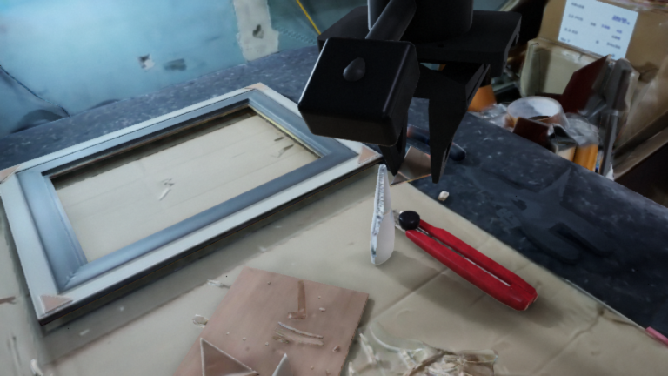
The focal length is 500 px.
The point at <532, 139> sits 28 inches from the camera.
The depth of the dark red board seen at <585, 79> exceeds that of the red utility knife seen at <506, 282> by 15 inches.
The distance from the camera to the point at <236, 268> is 19 inches.
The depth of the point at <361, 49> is 8 inches.
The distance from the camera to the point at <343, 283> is 18 inches.
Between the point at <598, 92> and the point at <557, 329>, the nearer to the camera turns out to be the point at <557, 329>.
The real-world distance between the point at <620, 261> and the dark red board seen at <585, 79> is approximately 18 inches.
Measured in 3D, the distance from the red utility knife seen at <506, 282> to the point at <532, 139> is 13 inches.
